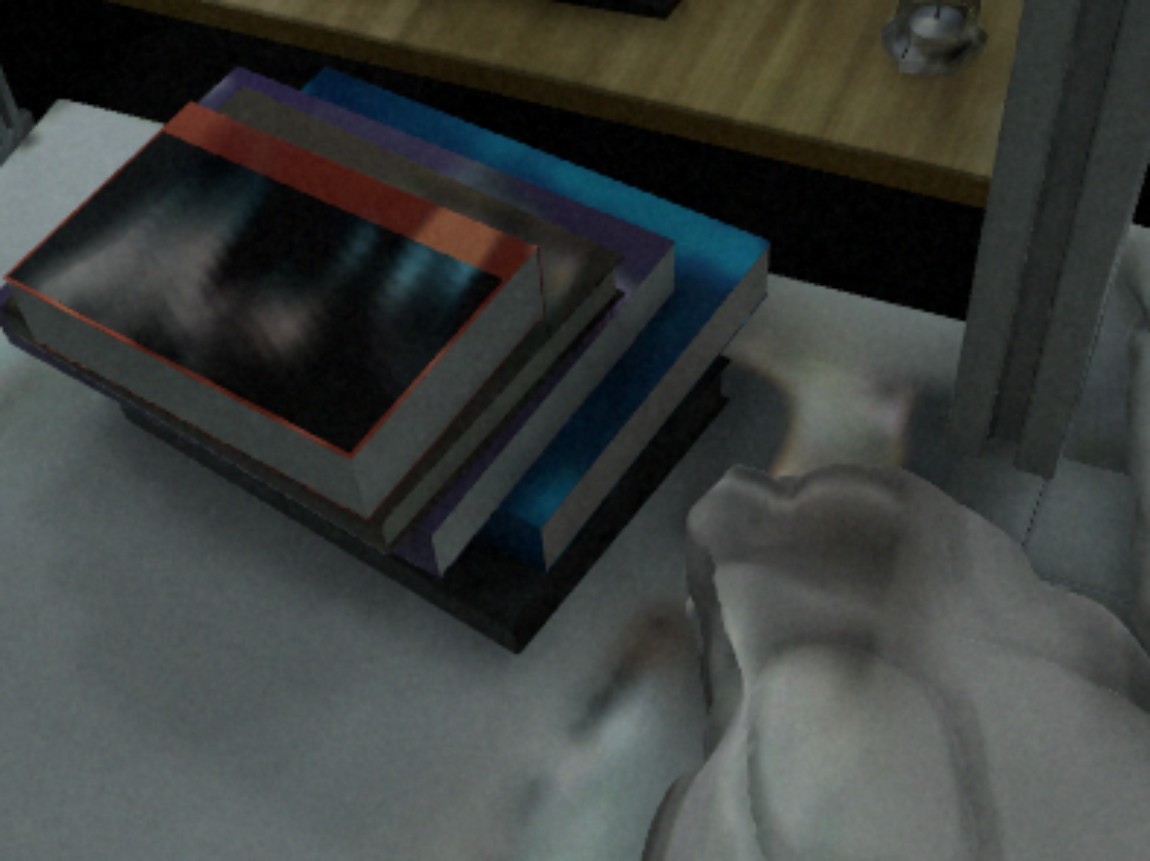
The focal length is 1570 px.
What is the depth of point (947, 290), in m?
1.721
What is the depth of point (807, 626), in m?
0.610
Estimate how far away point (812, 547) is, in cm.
65.3
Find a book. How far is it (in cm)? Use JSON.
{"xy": [182, 275], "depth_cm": 64.9}
